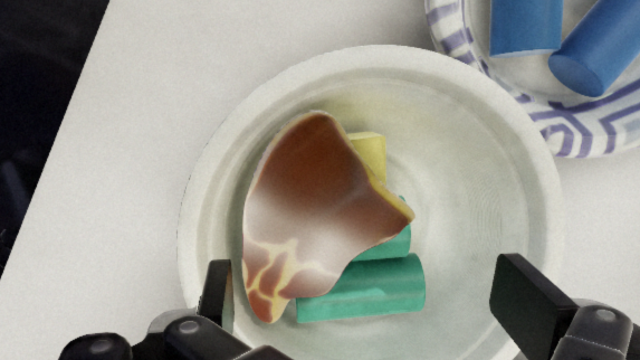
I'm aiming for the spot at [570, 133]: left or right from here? right
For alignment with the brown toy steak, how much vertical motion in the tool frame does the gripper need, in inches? up 0.6
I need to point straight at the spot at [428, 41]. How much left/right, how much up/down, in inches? right 1.8 and up 2.7
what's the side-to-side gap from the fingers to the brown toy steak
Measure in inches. left 0.3
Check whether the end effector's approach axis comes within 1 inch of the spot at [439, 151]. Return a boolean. false
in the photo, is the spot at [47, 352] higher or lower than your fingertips lower
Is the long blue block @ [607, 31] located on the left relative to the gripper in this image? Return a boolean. false
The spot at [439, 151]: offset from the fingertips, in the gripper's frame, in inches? right 2.0, up 0.9 and forward 2.8
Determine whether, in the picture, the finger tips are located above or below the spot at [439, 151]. below
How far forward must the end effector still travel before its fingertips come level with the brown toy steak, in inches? 1.4
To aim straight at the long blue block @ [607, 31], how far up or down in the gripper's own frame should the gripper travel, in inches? up 2.9
